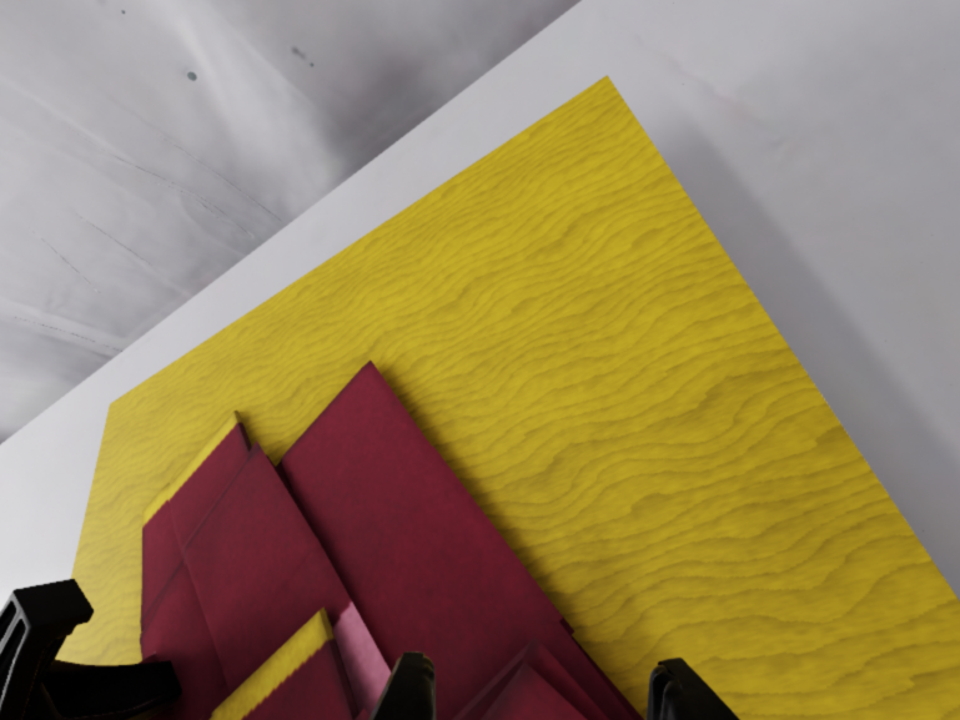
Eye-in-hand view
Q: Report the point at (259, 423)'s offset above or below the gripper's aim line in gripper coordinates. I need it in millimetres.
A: down by 24
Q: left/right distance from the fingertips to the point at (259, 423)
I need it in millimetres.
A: left by 151
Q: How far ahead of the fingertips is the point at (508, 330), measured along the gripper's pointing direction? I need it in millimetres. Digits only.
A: 166
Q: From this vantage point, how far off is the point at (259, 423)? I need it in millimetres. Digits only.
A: 300
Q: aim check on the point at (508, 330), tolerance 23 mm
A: No.
